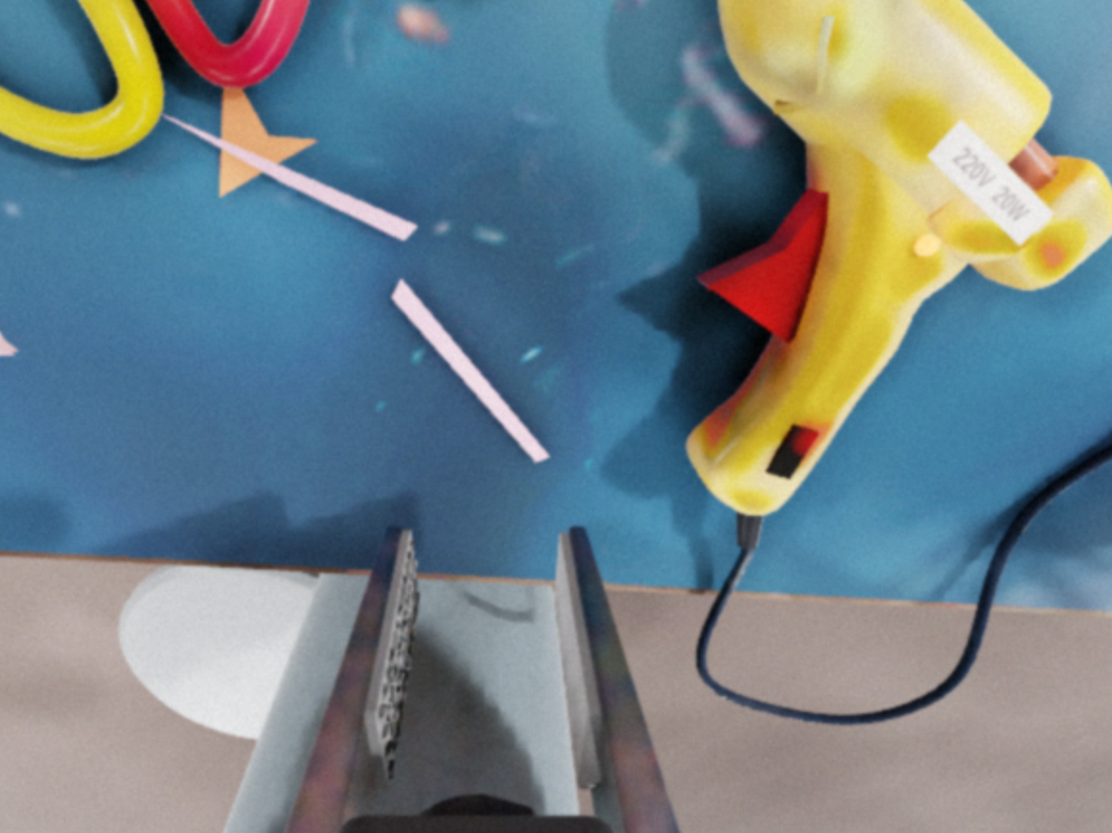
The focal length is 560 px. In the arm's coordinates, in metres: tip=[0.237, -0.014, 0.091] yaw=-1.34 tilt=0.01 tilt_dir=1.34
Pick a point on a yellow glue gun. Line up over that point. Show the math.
Yellow glue gun: pixel (889, 106)
Going straight down, the gripper lands at: (487, 473)
Error right in the image ≈ 0.078 m
Error up in the image ≈ 0.101 m
Image right, in the arm's axes = (cos(yaw), sin(yaw)) = (cos(-1.34), sin(-1.34)) = (0.229, -0.973)
Image up, in the arm's axes = (-sin(yaw), cos(yaw)) = (0.973, 0.229)
Move = error right · image right + error up · image up = 0.078 · (0.229, -0.973) + 0.101 · (0.973, 0.229) = (0.116, -0.053) m
Goal = tip + move = (0.237, -0.014) + (0.116, -0.053) = (0.353, -0.067) m
Length of the move = √(0.116² + (-0.053)²) = 0.128 m
Already lined up (within 0.02 m)? 0.128 ≥ 0.02, so no
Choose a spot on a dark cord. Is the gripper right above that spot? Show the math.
Dark cord: pixel (920, 703)
Going straight down, the gripper lands at: (487, 473)
Error right in the image ≈ 0.163 m
Error up in the image ≈ -0.092 m
Image right, in the arm's axes = (cos(yaw), sin(yaw)) = (cos(-1.34), sin(-1.34)) = (0.229, -0.973)
Image up, in the arm's axes = (-sin(yaw), cos(yaw)) = (0.973, 0.229)
Move = error right · image right + error up · image up = 0.163 · (0.229, -0.973) + (-0.092) · (0.973, 0.229) = (-0.052, -0.180) m
Goal = tip + move = (0.237, -0.014) + (-0.052, -0.180) = (0.185, -0.194) m
Length of the move = √((-0.052)² + (-0.180)²) = 0.187 m
Lined up (within 0.02 m)? 0.187 ≥ 0.02, so no
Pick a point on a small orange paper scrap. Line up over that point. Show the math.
Small orange paper scrap: pixel (237, 131)
Going straight down, the gripper lands at: (487, 473)
Error right in the image ≈ -0.057 m
Error up in the image ≈ 0.097 m
Image right, in the arm's axes = (cos(yaw), sin(yaw)) = (cos(-1.34), sin(-1.34)) = (0.229, -0.973)
Image up, in the arm's axes = (-sin(yaw), cos(yaw)) = (0.973, 0.229)
Move = error right · image right + error up · image up = -0.057 · (0.229, -0.973) + 0.097 · (0.973, 0.229) = (0.081, 0.078) m
Goal = tip + move = (0.237, -0.014) + (0.081, 0.078) = (0.318, 0.064) m
Length of the move = √(0.081² + 0.078²) = 0.112 m
Already lined up (within 0.02 m)? 0.112 ≥ 0.02, so no
